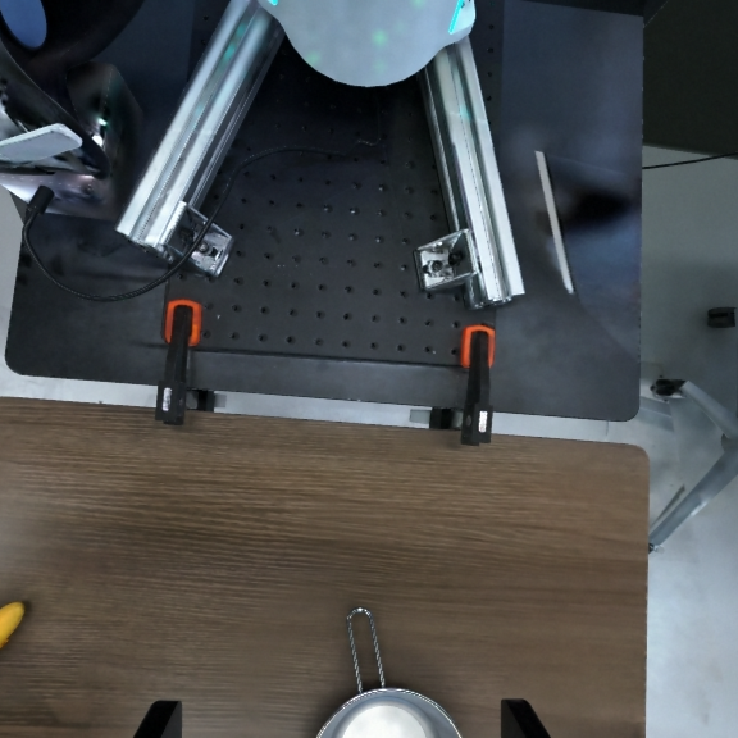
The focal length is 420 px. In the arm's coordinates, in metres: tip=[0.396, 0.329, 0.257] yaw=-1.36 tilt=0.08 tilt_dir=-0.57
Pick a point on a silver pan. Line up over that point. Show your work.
Silver pan: pixel (369, 719)
Going straight down, the gripper lands at: (318, 496)
Offset right in the picture ≈ 0.046 m
Offset up in the picture ≈ -0.194 m
Picture right, in the arm's axes = (cos(yaw), sin(yaw)) = (cos(-1.36), sin(-1.36)) = (0.209, -0.978)
Picture up, in the arm's axes = (-sin(yaw), cos(yaw)) = (0.978, 0.209)
Move = offset right · picture right + offset up · picture up = 0.046 · (0.209, -0.978) + (-0.194) · (0.978, 0.209) = (-0.180, -0.086) m
Target = tip + move = (0.396, 0.329) + (-0.180, -0.086) = (0.216, 0.243) m
Distance to move = √((-0.180)² + (-0.086)²) = 0.199 m
Lined up already (within 0.02 m)? 0.199 ≥ 0.02, so no
